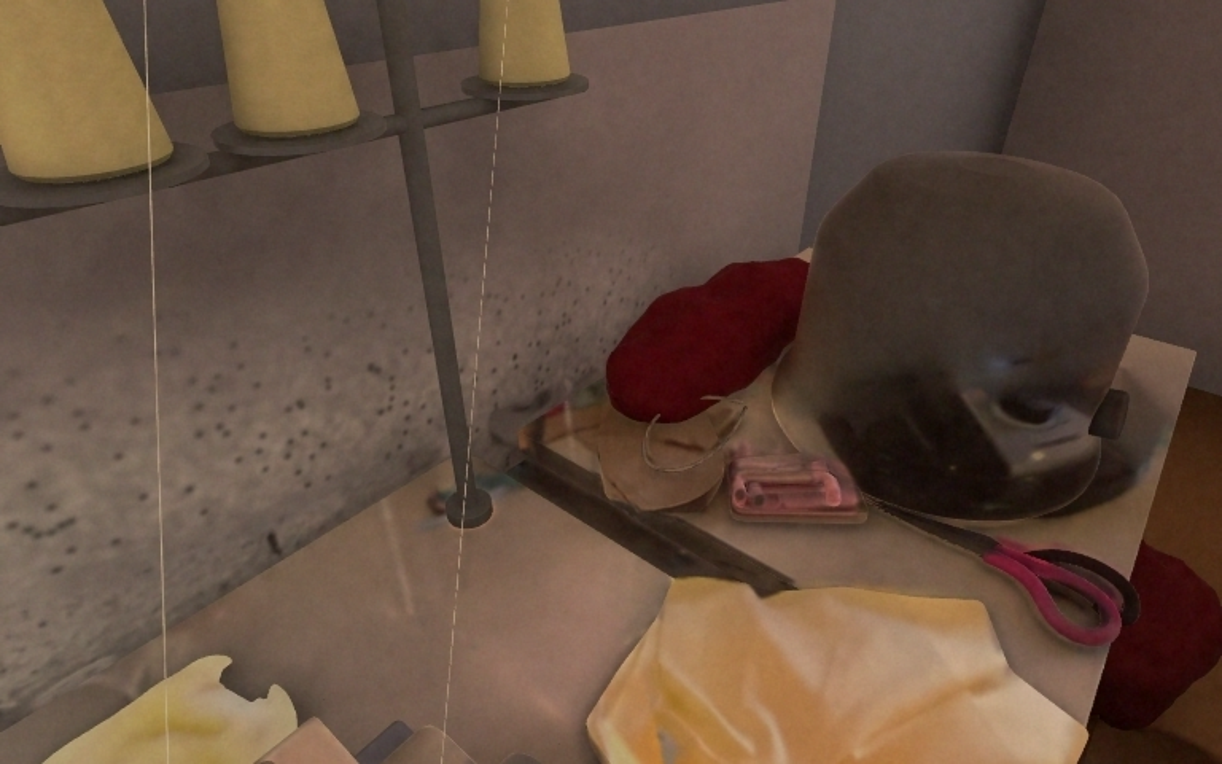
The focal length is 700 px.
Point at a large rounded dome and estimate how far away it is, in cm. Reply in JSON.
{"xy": [907, 301], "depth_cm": 53.9}
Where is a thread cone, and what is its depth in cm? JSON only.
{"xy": [272, 72], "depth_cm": 34.6}
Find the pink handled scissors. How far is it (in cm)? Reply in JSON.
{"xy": [990, 548], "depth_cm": 57.5}
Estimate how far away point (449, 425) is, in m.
0.556
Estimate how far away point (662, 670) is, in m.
0.462
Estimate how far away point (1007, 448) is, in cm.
56.9
